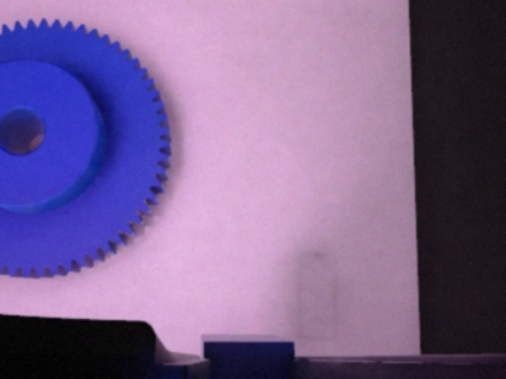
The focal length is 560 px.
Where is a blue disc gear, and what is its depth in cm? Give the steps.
Location: (96, 88)
Opposite edges: (36, 27), (36, 278)
Apparent size = 278 − 27 = 251 px
Physical size ≈ 6.0 cm
Distance = focal length × physical size ÷ apparent size = 560 × 6.0 ÷ 251 = 13.4 cm
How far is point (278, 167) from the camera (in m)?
0.138
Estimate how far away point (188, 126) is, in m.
0.140
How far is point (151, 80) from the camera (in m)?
0.132
